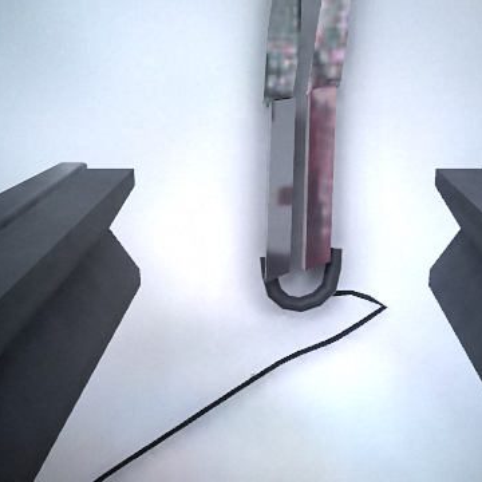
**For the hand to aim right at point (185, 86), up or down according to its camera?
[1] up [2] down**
1

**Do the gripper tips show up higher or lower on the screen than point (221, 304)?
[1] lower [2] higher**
2

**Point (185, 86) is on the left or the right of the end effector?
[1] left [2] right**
1

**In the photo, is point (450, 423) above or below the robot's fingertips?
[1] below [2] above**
1

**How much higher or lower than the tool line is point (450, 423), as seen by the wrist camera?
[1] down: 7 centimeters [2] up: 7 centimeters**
1

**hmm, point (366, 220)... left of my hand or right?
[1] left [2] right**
2

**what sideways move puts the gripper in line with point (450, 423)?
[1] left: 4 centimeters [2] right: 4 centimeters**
2

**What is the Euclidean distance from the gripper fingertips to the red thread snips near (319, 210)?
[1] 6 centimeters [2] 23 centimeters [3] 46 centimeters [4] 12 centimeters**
1

